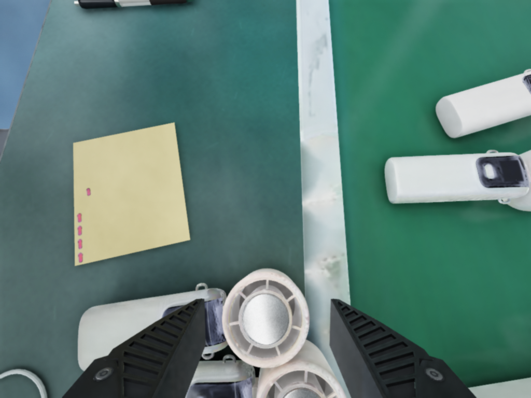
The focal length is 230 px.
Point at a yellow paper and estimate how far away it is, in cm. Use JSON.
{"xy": [120, 199], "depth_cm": 21.8}
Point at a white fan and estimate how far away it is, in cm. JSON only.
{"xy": [459, 186], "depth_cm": 19.9}
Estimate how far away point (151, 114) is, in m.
0.243
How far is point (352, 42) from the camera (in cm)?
28.0
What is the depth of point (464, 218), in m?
0.226
